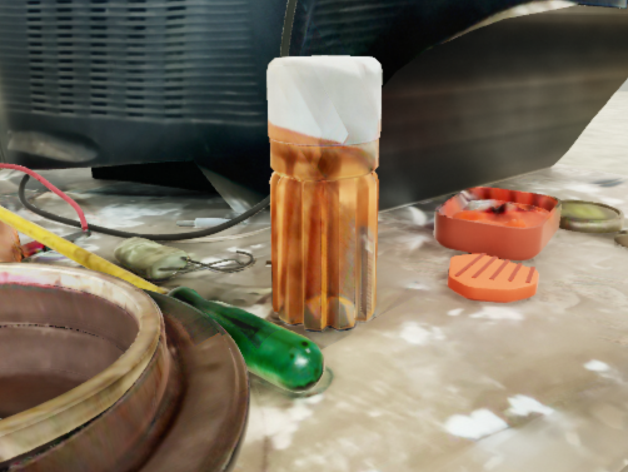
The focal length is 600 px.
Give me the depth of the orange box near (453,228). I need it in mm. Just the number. 401
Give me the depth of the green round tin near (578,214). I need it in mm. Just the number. 456
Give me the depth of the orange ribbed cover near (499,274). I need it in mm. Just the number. 344
